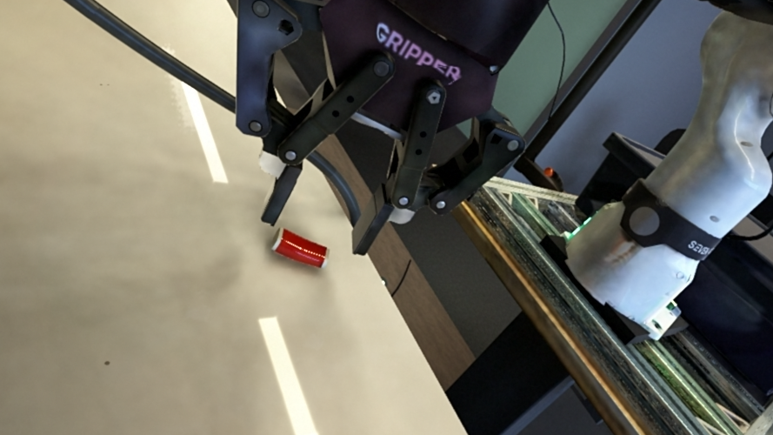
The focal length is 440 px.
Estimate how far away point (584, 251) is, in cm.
57.0
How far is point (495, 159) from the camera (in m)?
0.216
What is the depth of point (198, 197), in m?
0.239
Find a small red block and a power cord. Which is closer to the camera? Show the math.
Small red block: pixel (284, 244), depth ~ 23.4 cm
Power cord: pixel (151, 53), depth ~ 21.0 cm
Compare the depths: 21.0 < 23.4
Closer: power cord
